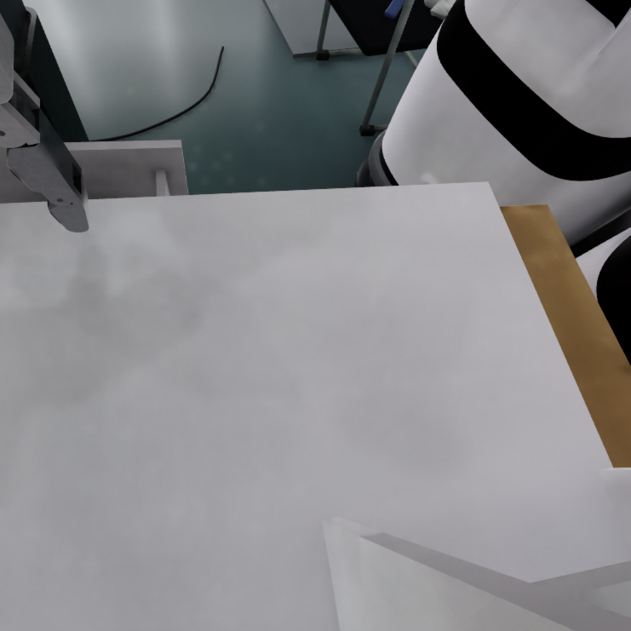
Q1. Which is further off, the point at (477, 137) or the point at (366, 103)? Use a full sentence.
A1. Between the point at (477, 137) and the point at (366, 103), the more distant from the lens is the point at (366, 103).

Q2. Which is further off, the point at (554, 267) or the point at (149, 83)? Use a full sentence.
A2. Between the point at (554, 267) and the point at (149, 83), the more distant from the lens is the point at (149, 83).

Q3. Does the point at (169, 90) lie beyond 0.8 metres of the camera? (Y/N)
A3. Y

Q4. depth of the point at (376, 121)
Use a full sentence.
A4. The distance from the camera to the point at (376, 121) comes out to 1.65 metres.

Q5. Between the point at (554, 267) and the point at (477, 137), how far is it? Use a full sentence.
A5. As the crow flies, the point at (477, 137) to the point at (554, 267) is 0.45 metres.

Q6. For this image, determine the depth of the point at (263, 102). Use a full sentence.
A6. The z-distance from the camera to the point at (263, 102) is 1.57 metres.

